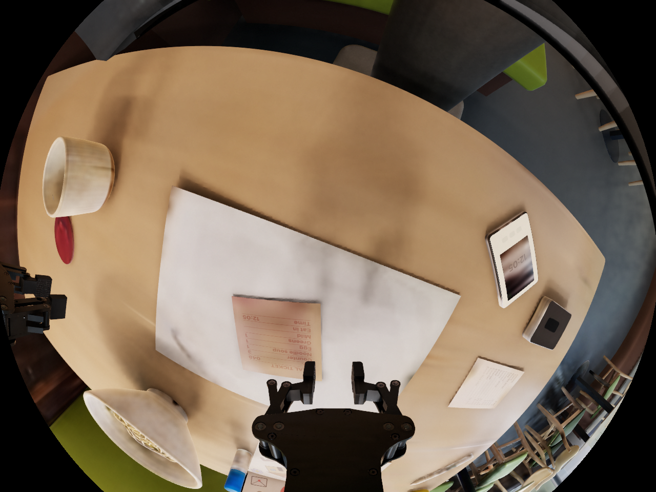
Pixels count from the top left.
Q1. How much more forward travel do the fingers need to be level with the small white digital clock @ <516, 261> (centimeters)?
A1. 3.4

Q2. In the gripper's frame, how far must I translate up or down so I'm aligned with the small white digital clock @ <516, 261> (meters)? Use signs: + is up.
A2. +0.079

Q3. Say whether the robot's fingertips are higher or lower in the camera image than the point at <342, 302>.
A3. lower

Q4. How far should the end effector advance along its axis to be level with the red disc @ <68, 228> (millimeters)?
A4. 41

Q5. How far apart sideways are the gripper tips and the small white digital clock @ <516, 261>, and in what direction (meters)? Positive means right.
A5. +0.188

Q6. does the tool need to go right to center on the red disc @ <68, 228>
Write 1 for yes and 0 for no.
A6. 0

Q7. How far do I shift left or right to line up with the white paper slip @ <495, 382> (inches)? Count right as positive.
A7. +8.8

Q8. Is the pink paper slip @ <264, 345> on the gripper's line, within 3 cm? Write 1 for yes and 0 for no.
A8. 0

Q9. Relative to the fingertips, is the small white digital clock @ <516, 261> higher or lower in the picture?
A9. higher

